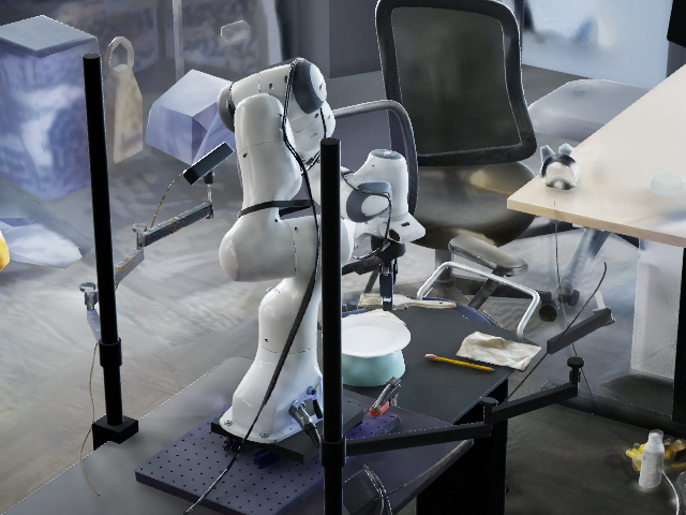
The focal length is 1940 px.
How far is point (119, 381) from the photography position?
12.242 ft

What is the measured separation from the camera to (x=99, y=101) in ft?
11.42

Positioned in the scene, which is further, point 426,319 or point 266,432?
point 426,319

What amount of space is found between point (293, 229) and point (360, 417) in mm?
413

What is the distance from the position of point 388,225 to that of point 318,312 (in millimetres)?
778

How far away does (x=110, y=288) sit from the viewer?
11.943 ft

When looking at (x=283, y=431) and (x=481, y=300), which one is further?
(x=481, y=300)

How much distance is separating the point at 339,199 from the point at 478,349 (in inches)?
49.37

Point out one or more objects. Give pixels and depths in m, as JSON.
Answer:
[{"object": "beige cloth", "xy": [510, 355], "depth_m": 4.281}, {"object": "paintbrush", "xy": [402, 303], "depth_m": 4.219}, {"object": "white plate", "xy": [364, 336], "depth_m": 4.223}]

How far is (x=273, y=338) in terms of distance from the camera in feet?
11.99

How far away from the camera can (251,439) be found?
3.64m

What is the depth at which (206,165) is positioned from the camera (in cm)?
414.4

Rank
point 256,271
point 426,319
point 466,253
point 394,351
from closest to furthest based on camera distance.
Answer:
point 256,271, point 394,351, point 426,319, point 466,253

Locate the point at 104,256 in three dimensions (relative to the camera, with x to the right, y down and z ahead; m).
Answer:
(-0.444, -0.001, 3.609)

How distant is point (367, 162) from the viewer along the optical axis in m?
4.07

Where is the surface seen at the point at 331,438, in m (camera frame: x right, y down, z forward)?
(-0.019, 0.308, 3.301)

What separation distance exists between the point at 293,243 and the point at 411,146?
1.61 m

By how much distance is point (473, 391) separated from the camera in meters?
4.15
